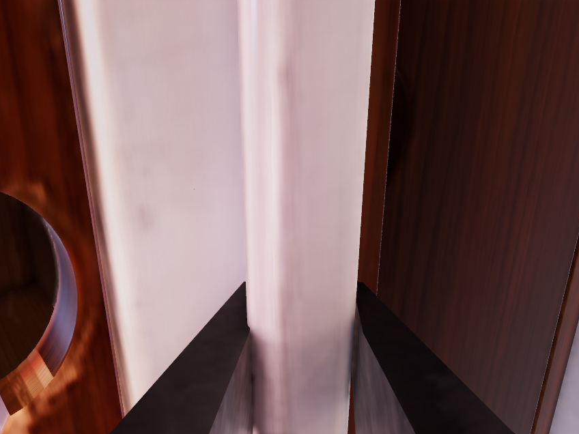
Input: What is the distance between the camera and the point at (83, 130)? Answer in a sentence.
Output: The distance between the lens and the point at (83, 130) is 4.0 inches.
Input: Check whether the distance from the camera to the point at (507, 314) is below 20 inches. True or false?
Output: true
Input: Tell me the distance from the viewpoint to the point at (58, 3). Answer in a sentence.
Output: From the lens, the point at (58, 3) is about 3.7 inches away.
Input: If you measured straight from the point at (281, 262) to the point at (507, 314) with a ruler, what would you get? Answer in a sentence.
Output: From the point at (281, 262) to the point at (507, 314) it is 6.5 inches.
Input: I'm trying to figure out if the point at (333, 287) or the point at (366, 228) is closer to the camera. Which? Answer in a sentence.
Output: Of the two, the point at (333, 287) and the point at (366, 228), the one nearest the camera is the point at (333, 287).
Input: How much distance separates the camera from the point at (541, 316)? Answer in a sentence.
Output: Seen from the camera, the point at (541, 316) lies at a depth of 9.7 inches.
